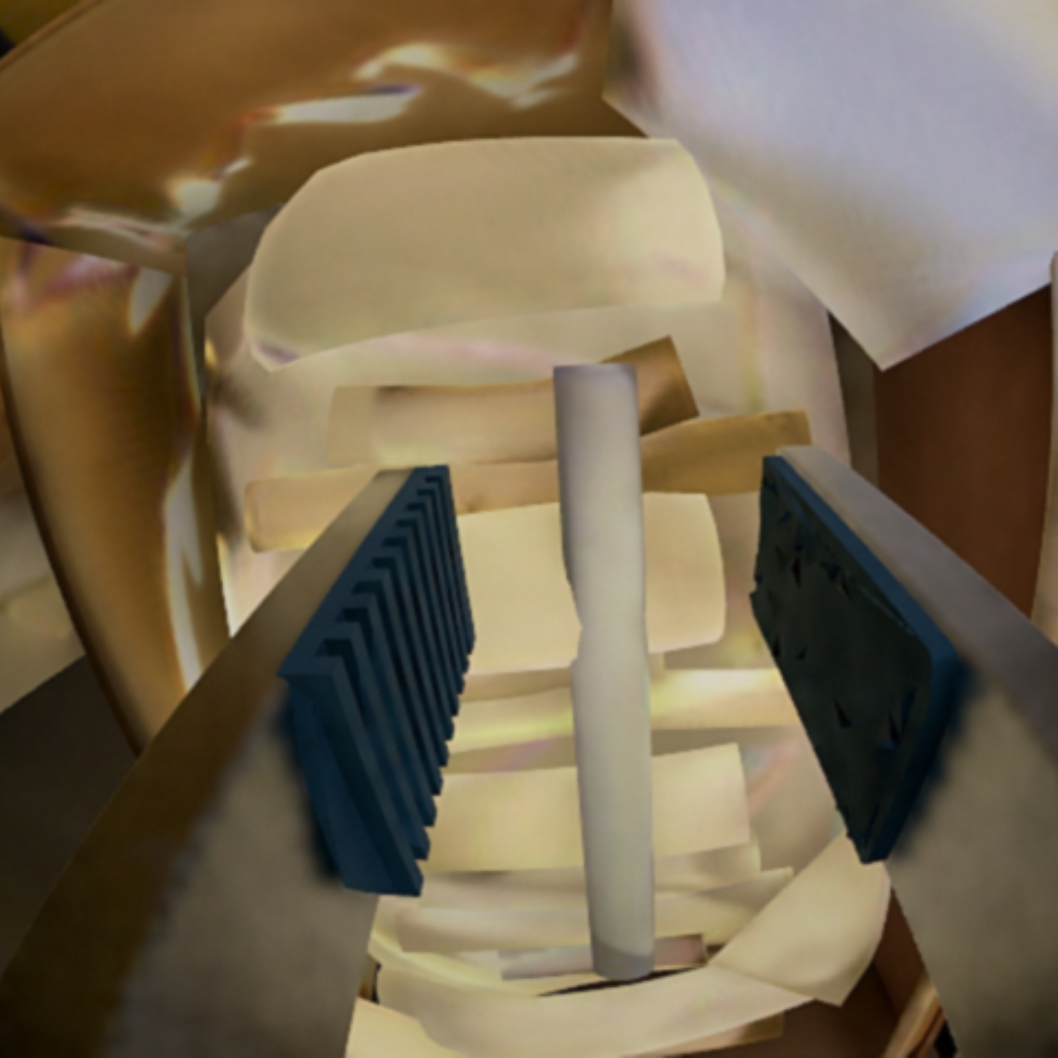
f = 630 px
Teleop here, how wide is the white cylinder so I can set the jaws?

1.5cm

